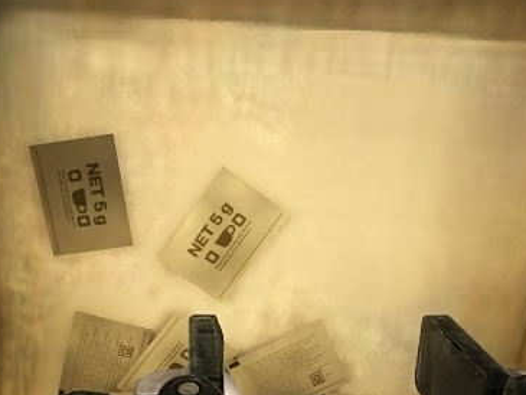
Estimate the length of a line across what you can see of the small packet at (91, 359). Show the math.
True span ≈ 3.9 cm
Endpoints: (66, 354), (130, 367)
Span in the image = √((130 - 66)² + (367 - 354)²) = 65 px
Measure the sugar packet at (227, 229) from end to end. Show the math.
True span ≈ 6.4 cm
Endpoints: (191, 282), (256, 189)
Span in the image = √((256 - 191)² + (282 - 189)²) = 113 px
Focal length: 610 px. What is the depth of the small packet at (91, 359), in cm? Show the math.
Distance from the camera = focal length · true span / span in the image = 610 · 3.9 / 65 = 36.6 cm
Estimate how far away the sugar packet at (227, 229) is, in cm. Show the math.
Distance from the camera = focal length · true span / span in the image = 610 · 6.4 / 113 = 34.5 cm
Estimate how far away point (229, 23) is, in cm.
30.3
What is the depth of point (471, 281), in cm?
34.2
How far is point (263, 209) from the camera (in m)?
0.329
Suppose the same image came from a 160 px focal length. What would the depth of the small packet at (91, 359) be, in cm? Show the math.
Distance from the camera = focal length · true span / span in the image = 160 · 3.9 / 65 = 9.6 cm
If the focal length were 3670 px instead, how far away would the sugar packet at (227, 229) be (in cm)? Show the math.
Distance from the camera = focal length · true span / span in the image = 3670 · 6.4 / 113 = 207.9 cm
